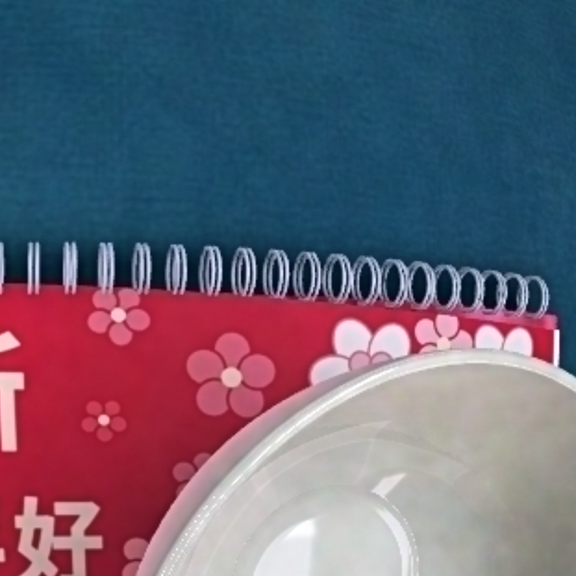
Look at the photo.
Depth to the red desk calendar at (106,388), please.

6.4 inches

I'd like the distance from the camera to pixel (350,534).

6.0 inches

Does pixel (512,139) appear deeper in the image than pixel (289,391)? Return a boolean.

true

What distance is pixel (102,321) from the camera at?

6.4 inches

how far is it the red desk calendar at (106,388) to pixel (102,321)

0.7 inches

